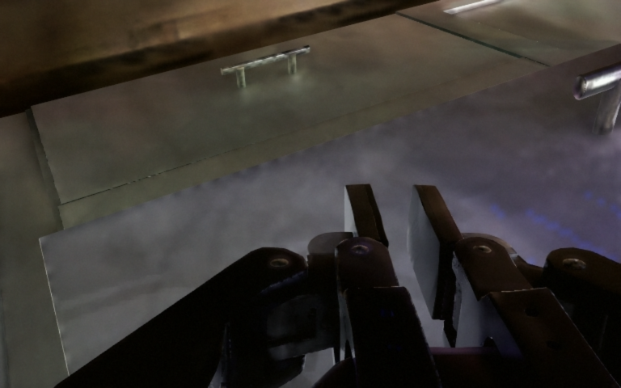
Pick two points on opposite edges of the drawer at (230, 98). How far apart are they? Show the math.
Real span ≈ 58.7 cm
Edges: (46, 155), (445, 32)
Apparent span = √((445 - 46)² + (155 - 32)²) = 418 px
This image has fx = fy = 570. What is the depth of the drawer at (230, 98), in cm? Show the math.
Depth = focal length × real span / apparent span = 570 × 58.7 / 418 = 80.0 cm
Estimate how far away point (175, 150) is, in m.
0.63
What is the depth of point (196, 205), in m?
0.26
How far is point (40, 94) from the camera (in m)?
0.92
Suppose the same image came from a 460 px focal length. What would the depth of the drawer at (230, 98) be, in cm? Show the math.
Depth = focal length × real span / apparent span = 460 × 58.7 / 418 = 64.6 cm
